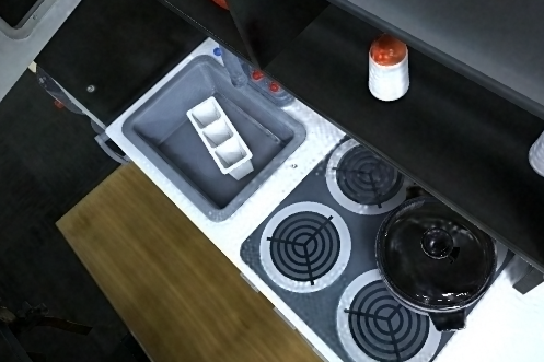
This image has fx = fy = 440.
Width-wise, the three-compartment container at pixel x=212, y=127 comes in at 5.1 cm.
The longest side of the three-compartment container at pixel x=212, y=127 is approximately 13.6 cm.
Along the camera's viewing axis, the white shaker at pixel x=385, y=61 is 34.3 cm out.
Between the pot at pixel x=440, y=317 and the three-compartment container at pixel x=212, y=127, the one that comes first in depth is the pot.
The camera depth at the faucet at pixel x=236, y=74 is 54.1 cm.
